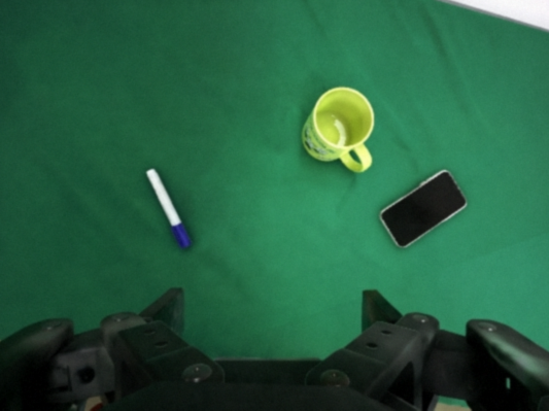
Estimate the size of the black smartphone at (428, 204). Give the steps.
Real span ≈ 14.9 cm
Edge pixels: (388, 231), (457, 185)
Apparent span = √((457 - 388)² + (231 - 185)²) = 83 px
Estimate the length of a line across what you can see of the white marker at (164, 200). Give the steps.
Real span ≈ 9.4 cm
Edge pixels: (149, 169), (177, 224)
Apparent span = √((177 - 149)² + (224 - 169)²) = 62 px
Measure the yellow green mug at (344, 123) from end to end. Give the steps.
Real span ≈ 10.9 cm
Edge pixels: (332, 160), (355, 90)
Apparent span = √((355 - 332)² + (160 - 90)²) = 74 px
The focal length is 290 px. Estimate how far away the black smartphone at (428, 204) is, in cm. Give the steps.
Depth = focal length · real span / apparent span = 290 · 14.9 / 83 = 52.1 cm
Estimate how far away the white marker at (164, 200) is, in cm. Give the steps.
Depth = focal length · real span / apparent span = 290 · 9.4 / 62 = 44.0 cm
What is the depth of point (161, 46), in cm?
47.5
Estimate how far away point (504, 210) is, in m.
0.526
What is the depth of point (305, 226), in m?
0.487
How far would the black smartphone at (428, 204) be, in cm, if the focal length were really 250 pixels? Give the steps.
Depth = focal length · real span / apparent span = 250 · 14.9 / 83 = 44.9 cm
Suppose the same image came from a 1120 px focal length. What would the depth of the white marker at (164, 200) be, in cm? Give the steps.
Depth = focal length · real span / apparent span = 1120 · 9.4 / 62 = 169.8 cm
